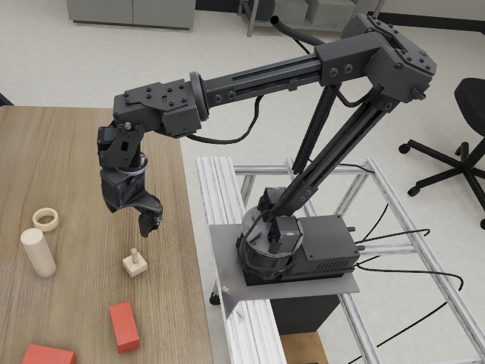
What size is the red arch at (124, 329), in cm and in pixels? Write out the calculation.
True size ≈ 6.7 cm
Endpoints: (118, 304), (130, 350)
Size in the image = √((130 − 118)² + (350 − 304)²) = 48 px
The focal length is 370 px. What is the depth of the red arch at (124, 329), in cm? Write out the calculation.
Depth = focal length × true size ÷ size in the image = 370 × 6.7 ÷ 48 = 51.6 cm
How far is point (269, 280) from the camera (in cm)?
62.3
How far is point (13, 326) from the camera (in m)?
0.53
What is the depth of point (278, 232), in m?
0.52
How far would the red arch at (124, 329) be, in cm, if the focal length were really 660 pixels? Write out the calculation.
Depth = focal length × true size ÷ size in the image = 660 × 6.7 ÷ 48 = 92.1 cm
